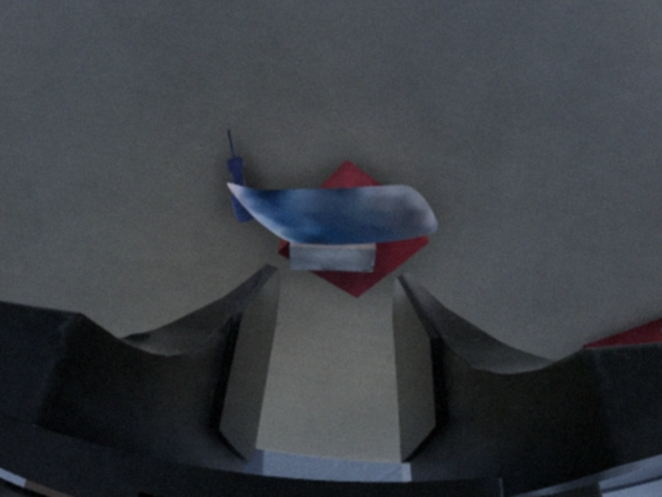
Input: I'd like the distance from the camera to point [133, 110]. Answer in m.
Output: approximately 0.134 m
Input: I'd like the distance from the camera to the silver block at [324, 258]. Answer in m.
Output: approximately 0.149 m
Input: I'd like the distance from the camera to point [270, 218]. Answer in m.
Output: approximately 0.137 m
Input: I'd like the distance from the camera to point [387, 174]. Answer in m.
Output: approximately 0.152 m
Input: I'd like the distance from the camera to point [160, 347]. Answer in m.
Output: approximately 0.068 m
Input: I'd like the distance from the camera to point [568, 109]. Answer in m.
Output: approximately 0.130 m
